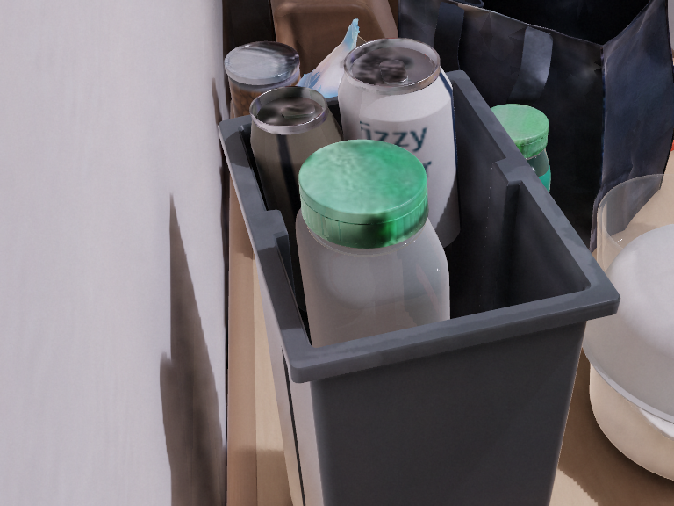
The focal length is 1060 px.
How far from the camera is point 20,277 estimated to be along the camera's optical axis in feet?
0.927

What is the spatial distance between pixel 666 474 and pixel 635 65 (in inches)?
15.32

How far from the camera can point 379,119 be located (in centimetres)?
59.0

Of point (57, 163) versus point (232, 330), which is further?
point (232, 330)

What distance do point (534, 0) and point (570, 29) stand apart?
0.153ft

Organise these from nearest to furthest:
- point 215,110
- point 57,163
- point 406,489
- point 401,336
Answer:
point 57,163 → point 401,336 → point 406,489 → point 215,110

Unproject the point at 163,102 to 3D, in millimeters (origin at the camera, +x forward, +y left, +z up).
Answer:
(684, 111, 97)

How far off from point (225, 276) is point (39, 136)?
0.819 meters

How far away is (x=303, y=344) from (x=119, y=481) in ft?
0.387

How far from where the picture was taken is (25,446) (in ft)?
0.888

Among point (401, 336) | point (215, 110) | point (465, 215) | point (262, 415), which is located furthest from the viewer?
point (215, 110)

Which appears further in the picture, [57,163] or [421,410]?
[421,410]

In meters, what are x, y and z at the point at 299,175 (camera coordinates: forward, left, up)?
(0.484, 0.017, 0.035)

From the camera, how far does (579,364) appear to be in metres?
0.955

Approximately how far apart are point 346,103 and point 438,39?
434mm

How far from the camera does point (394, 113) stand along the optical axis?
23.15 inches

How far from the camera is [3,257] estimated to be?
26.8 centimetres

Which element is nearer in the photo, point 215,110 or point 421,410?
point 421,410

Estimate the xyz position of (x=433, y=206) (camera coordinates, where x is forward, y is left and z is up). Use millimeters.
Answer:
(629, -57, 27)

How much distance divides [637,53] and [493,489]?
55.1 centimetres

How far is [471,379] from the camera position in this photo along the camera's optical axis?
525 millimetres

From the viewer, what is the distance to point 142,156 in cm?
55.4

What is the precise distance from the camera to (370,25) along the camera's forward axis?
1409 mm
